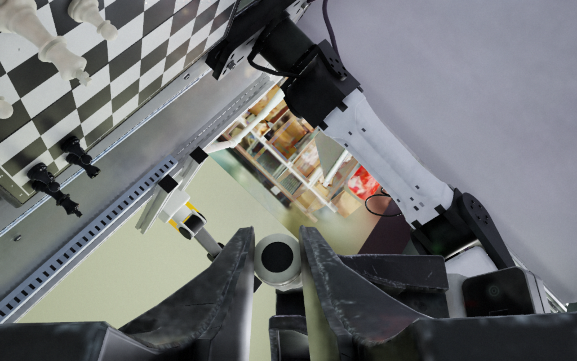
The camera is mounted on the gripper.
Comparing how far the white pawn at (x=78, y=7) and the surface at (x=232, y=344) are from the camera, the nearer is the surface at (x=232, y=344).
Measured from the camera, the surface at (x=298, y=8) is 650 mm away.
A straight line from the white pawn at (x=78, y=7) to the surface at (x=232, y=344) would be 197 mm long.
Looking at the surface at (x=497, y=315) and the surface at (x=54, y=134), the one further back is the surface at (x=54, y=134).
